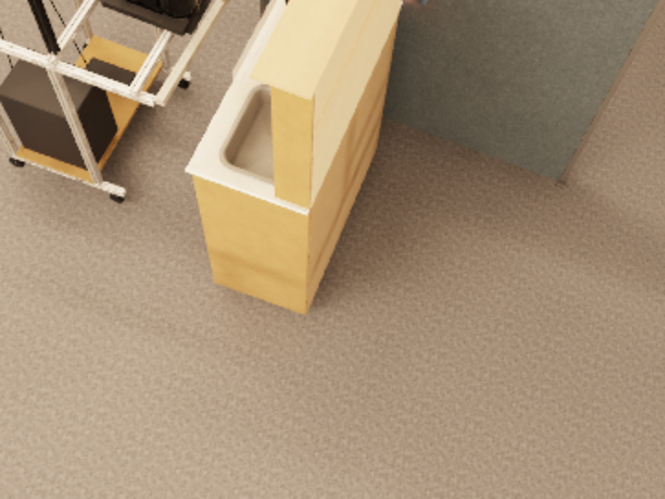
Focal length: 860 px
**Question:** which of the spot at column 424, row 81 and the spot at column 167, row 0 does the camera see from farther away
Reply in plain English.
**Answer:** Given the spot at column 424, row 81 and the spot at column 167, row 0, the farther one from the lens is the spot at column 424, row 81.

**Question:** Where along the depth axis is the spot at column 22, row 375, counting from the camera? Reply in plain English.
**Answer:** In this image, the depth of the spot at column 22, row 375 is roughly 2.41 m.

**Question:** Estimate the camera's range to the spot at column 10, row 338. Reply in plain English.
**Answer:** The spot at column 10, row 338 sits 2.45 m from the camera.

**Question:** If I'm looking through this camera, how far away is the spot at column 48, row 213? Reply in plain English.
**Answer:** Measured from the camera, the spot at column 48, row 213 is 2.62 m away.

**Question:** Give the 3D distance separating the spot at column 167, row 0 and the spot at column 154, row 257. Reply in plain English.
**Answer:** A string stretched from the spot at column 167, row 0 to the spot at column 154, row 257 would measure 0.79 m.

**Question:** The spot at column 424, row 81 to the spot at column 22, row 375, how far? Reply in plain English.
**Answer:** Measured point to point, the spot at column 424, row 81 and the spot at column 22, row 375 are 1.37 m apart.

**Question:** how far apart the spot at column 10, row 338 and the spot at column 48, row 213
Reply in plain English.
**Answer:** The spot at column 10, row 338 and the spot at column 48, row 213 sit about 0.38 m from each other.

